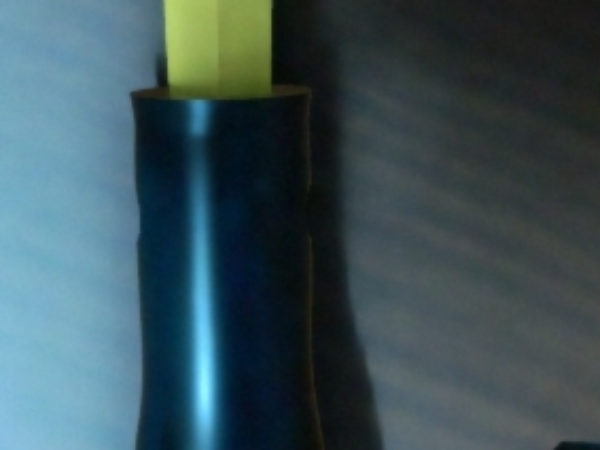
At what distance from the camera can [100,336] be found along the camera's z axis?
0.504 ft

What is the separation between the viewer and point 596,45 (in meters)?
0.148

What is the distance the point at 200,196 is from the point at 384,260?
0.027 metres

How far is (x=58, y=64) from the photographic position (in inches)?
5.77

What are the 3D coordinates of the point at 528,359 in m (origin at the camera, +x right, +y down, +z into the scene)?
(0.025, 0.014, 0.156)

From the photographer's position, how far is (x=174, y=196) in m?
0.135

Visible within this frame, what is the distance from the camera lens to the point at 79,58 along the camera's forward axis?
0.146 meters

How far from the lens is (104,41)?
146 mm

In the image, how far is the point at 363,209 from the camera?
5.95 inches

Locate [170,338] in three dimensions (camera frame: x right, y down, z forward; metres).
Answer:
(-0.012, 0.011, 0.138)

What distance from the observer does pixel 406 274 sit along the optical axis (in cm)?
15.3

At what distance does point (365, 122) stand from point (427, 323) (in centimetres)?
2.3

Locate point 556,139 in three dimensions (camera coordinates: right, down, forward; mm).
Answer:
(27, -9, 150)

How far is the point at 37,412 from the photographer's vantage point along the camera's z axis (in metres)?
0.155
